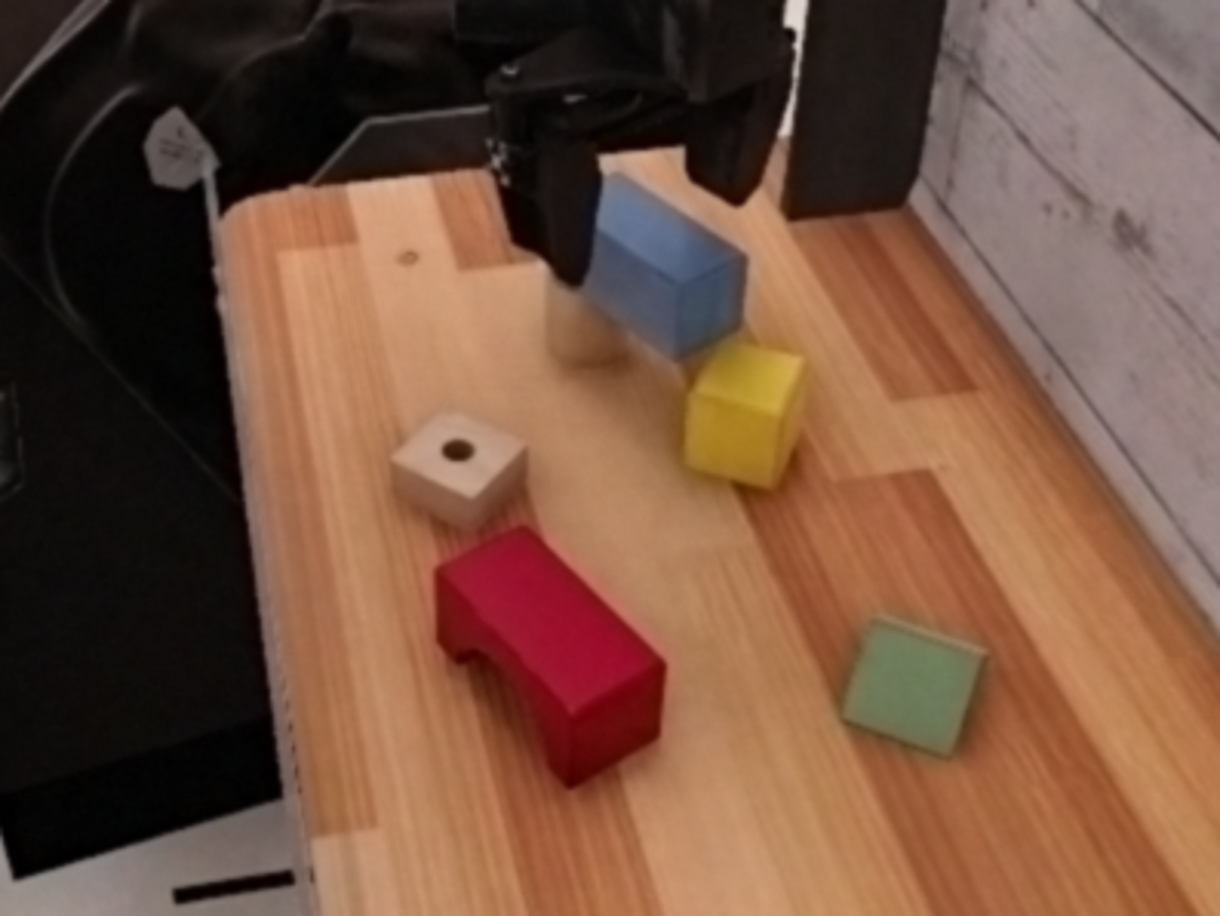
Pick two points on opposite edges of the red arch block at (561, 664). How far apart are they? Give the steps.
Physical size ≈ 6.6 cm
Edge pixels: (462, 553), (637, 749)
Size in pixels = √((637 - 462)² + (749 - 553)²) = 263 px
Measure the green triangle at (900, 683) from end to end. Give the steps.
Physical size ≈ 3.0 cm
Edge pixels: (854, 668), (970, 706)
Size in pixels = √((970 - 854)² + (706 - 668)²) = 122 px
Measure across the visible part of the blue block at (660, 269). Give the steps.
Physical size ≈ 3.8 cm
Edge pixels: (624, 325), (694, 218)
Size in pixels = √((694 - 624)² + (325 - 218)²) = 128 px
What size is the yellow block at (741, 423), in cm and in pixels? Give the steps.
Physical size ≈ 4.0 cm
Edge pixels: (728, 479), (761, 347)
Size in pixels = √((761 - 728)² + (479 - 347)²) = 136 px
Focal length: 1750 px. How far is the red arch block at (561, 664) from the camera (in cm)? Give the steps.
Distance from the camera = focal length · physical size / size in pixels = 1750 · 6.6 / 263 = 43.9 cm
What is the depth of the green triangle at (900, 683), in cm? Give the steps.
Distance from the camera = focal length · physical size / size in pixels = 1750 · 3.0 / 122 = 43.0 cm
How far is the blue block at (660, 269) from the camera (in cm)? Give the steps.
Distance from the camera = focal length · physical size / size in pixels = 1750 · 3.8 / 128 = 52.0 cm
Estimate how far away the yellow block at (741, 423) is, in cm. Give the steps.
Distance from the camera = focal length · physical size / size in pixels = 1750 · 4.0 / 136 = 51.5 cm
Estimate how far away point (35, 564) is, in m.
0.91
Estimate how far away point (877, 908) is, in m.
0.40
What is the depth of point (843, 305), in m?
0.58
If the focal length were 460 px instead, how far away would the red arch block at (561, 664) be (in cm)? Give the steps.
Distance from the camera = focal length · physical size / size in pixels = 460 · 6.6 / 263 = 11.5 cm
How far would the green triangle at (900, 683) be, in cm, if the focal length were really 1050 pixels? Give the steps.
Distance from the camera = focal length · physical size / size in pixels = 1050 · 3.0 / 122 = 25.8 cm
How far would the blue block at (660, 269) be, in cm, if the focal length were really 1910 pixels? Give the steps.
Distance from the camera = focal length · physical size / size in pixels = 1910 · 3.8 / 128 = 56.7 cm
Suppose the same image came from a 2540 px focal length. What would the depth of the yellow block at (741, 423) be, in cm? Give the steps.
Distance from the camera = focal length · physical size / size in pixels = 2540 · 4.0 / 136 = 74.7 cm
